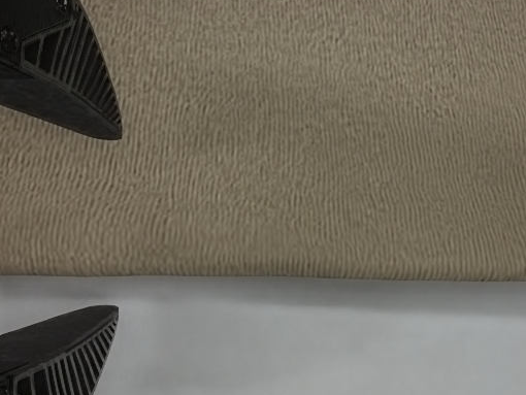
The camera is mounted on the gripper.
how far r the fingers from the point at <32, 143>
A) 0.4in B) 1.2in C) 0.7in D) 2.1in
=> D
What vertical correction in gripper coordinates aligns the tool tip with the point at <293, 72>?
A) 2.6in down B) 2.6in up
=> B
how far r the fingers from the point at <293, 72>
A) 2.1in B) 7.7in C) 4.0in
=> C
